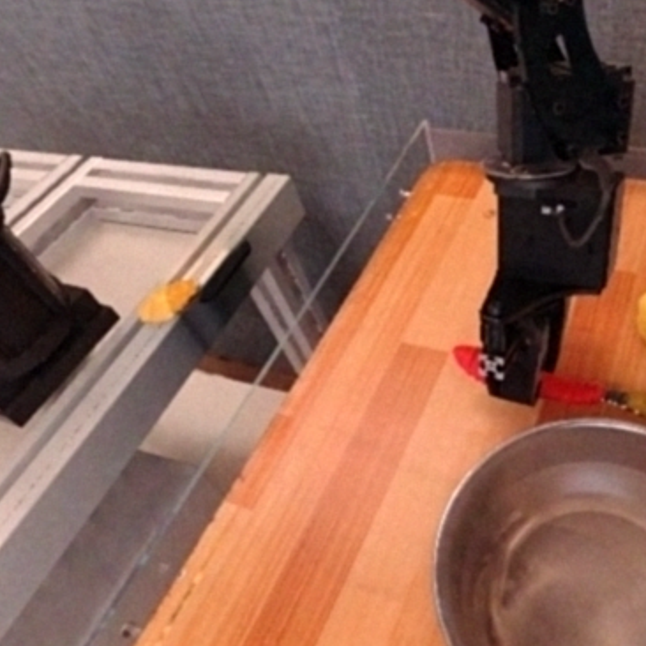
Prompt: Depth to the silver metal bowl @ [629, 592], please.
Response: The camera is 21.7 cm from the silver metal bowl @ [629, 592].

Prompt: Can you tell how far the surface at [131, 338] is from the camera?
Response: It's about 44.0 cm away.

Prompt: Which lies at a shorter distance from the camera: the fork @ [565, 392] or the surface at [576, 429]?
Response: The surface at [576, 429] is nearer.

